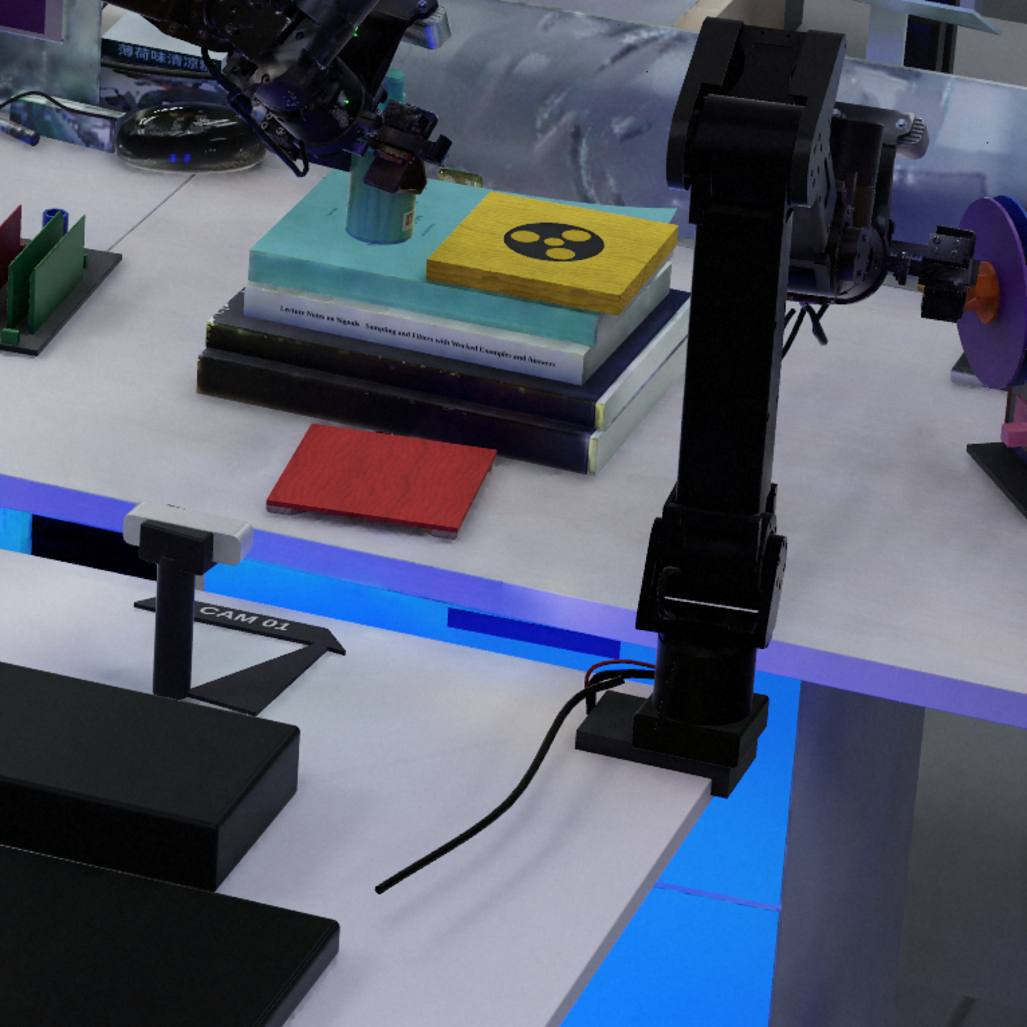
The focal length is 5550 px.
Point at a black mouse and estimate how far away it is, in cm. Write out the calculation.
Location: (157, 145)
Edge pixels: (191, 101), (191, 173)
Size in pixels = 173 - 101 = 72 px
Physical size ≈ 5.6 cm
Depth = focal length · physical size / size in pixels = 5550 · 5.6 / 72 = 431.7 cm
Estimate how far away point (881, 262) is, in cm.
364.6
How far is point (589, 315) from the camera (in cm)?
377.8
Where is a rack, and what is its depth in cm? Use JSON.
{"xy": [10, 275], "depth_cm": 391.0}
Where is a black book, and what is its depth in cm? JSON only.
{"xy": [263, 334], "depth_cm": 383.8}
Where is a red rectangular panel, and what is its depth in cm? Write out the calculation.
Location: (421, 490)
Edge pixels: (285, 466), (475, 495)
Size in pixels = √((475 - 285)² + (495 - 466)²) = 192 px
Physical size ≈ 13.1 cm
Depth = focal length · physical size / size in pixels = 5550 · 13.1 / 192 = 378.7 cm
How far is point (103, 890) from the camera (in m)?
3.167
